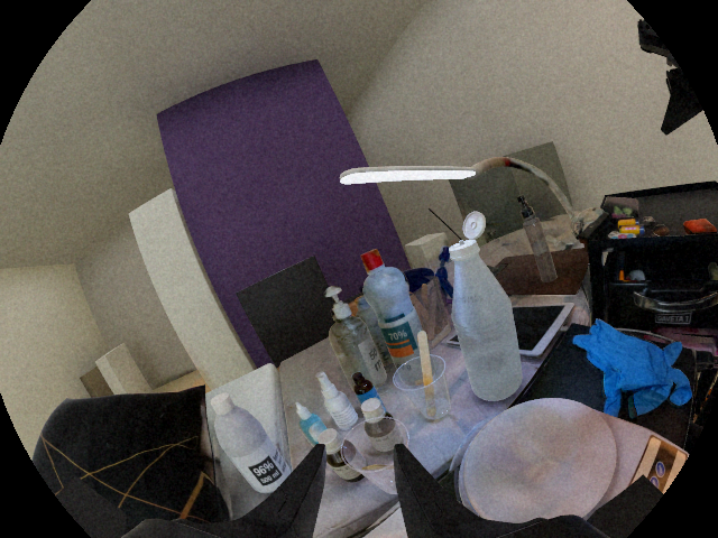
[request] Where along the depth axis is the alcohol bottle seen at (x=248, y=458), counting from the camera?
[reply] Roughly 26.4 cm
[request] please estimate depth for the small white spray bottle seen at (x=342, y=417)
[reply] Roughly 37.8 cm
[request] Estimate, in the real 3D scene, the distance from the alcohol bottle seen at (x=248, y=458) to the white plastic bottle seen at (x=475, y=298).
[reply] Roughly 35.6 cm
[request] Given the blue glove seen at (x=615, y=343) and the clear pump bottle seen at (x=346, y=336), return the one farther from the camera.
[reply] The clear pump bottle
[request] Please estimate how far the small white spray bottle seen at (x=342, y=417) lies from the clear pump bottle seen at (x=346, y=336).
[reply] Roughly 14.4 cm
[request] Checking: how far is the white plastic bottle seen at (x=475, y=298) from my camera right now?
[reply] Roughly 27.3 cm
[request] Distance of the surface at (x=194, y=423) from camera < 15 cm? Reply YES or NO.
[reply] NO
[request] Is the surface at (x=291, y=241) out past 100 cm from the camera? Reply YES or NO.
[reply] YES
